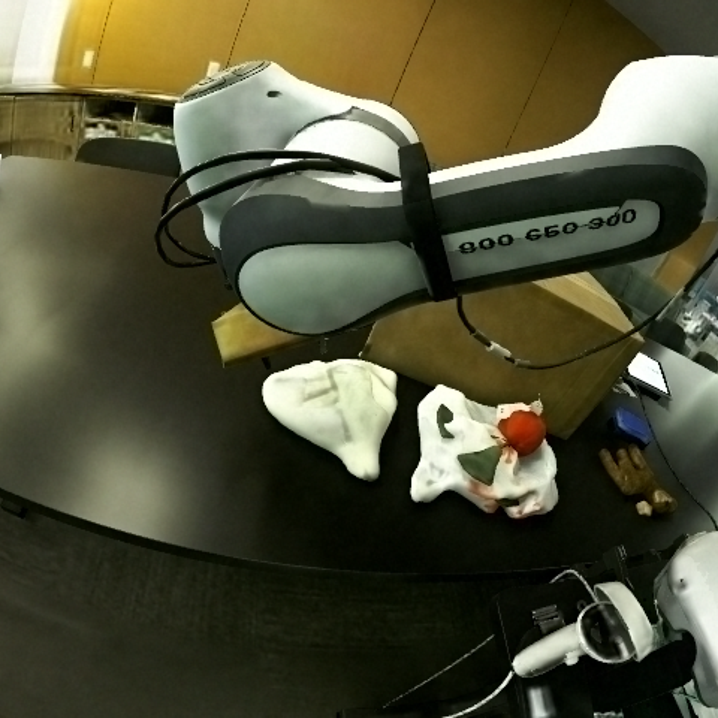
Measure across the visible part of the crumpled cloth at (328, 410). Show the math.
Real span ≈ 17.9 cm
Edges: (263, 394), (387, 426)
Apparent span = √((387 - 263)² + (426 - 394)²) = 128 px
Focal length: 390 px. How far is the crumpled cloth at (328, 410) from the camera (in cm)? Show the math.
Distance from the camera = focal length · real span / apparent span = 390 · 17.9 / 128 = 54.5 cm
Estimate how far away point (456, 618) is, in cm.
106.4
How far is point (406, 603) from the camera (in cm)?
106.2
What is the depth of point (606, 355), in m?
0.63
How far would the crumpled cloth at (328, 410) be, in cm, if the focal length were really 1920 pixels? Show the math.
Distance from the camera = focal length · real span / apparent span = 1920 · 17.9 / 128 = 268.5 cm
